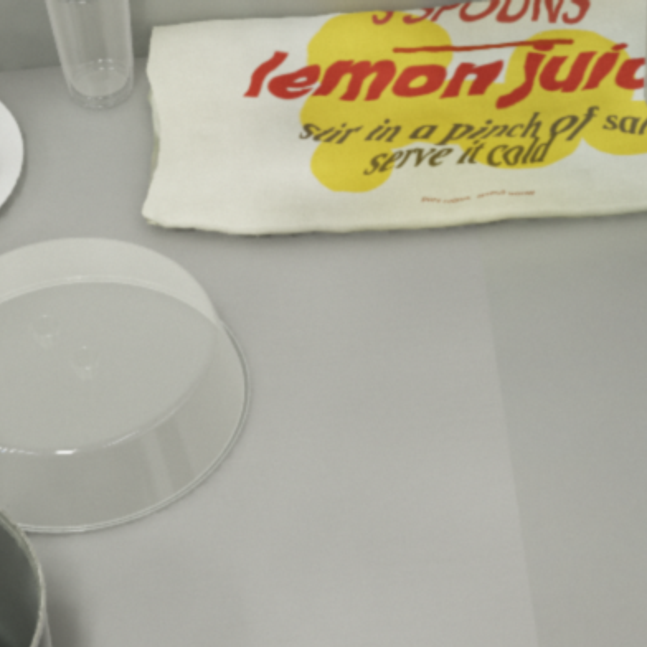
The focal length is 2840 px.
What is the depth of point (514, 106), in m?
2.211
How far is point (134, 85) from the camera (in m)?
2.299
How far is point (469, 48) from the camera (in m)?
2.255
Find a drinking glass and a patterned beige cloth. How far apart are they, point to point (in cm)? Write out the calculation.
Drinking glass: at (101, 53), depth ≈ 223.5 cm
Patterned beige cloth: at (306, 152), depth ≈ 220.3 cm
Difference across the image ≈ 18.0 cm
Depth difference = 223.5 − 220.3 = 3.2 cm
Straight-line distance = √(difference across the image² + depth difference²) = √(18.0² + 3.2²) = 18.3 cm
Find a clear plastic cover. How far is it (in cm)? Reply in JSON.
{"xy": [43, 329], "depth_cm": 204.4}
